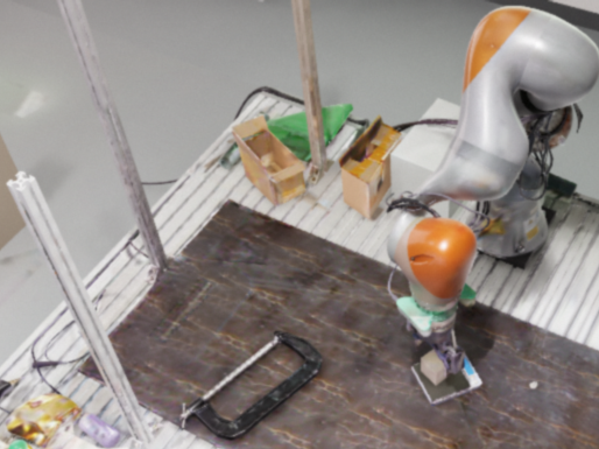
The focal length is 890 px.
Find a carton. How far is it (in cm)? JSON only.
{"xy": [367, 175], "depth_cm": 219.0}
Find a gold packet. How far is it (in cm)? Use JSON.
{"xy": [51, 416], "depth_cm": 190.9}
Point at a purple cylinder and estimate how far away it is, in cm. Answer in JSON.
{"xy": [91, 420], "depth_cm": 189.9}
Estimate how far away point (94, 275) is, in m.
2.210
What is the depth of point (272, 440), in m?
1.878
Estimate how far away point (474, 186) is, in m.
1.541
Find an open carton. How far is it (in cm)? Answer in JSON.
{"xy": [272, 159], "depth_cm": 241.4}
